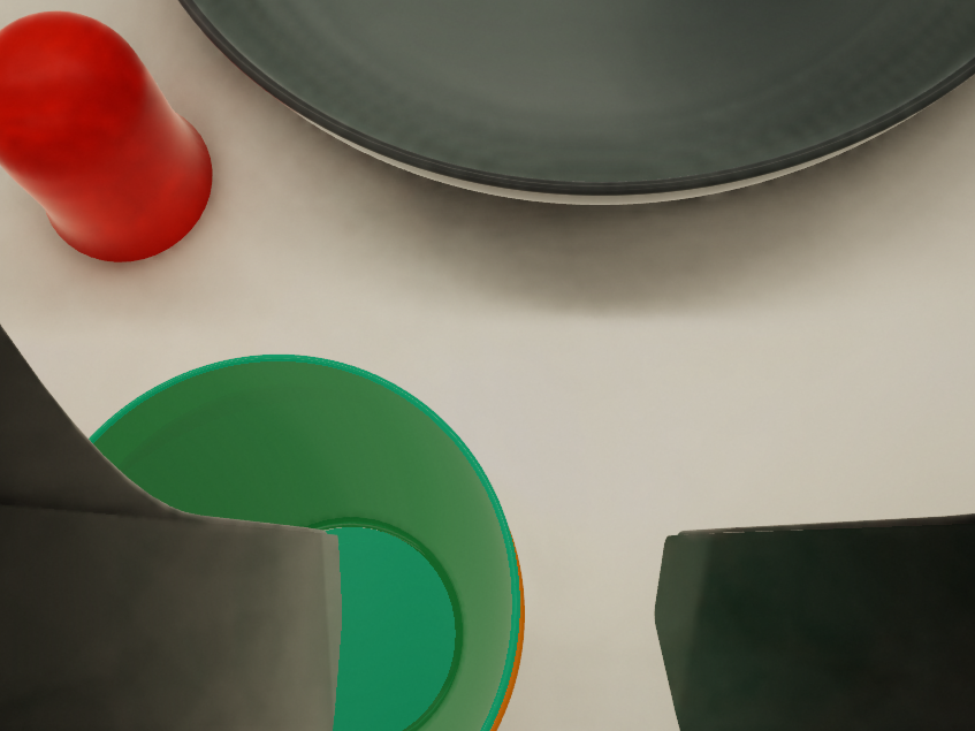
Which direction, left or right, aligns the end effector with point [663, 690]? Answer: Right
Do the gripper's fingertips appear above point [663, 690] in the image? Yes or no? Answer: Yes
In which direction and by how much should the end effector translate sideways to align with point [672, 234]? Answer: 5.3 cm right
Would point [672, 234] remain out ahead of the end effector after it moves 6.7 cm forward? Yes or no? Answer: Yes
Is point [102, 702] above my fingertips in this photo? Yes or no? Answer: No
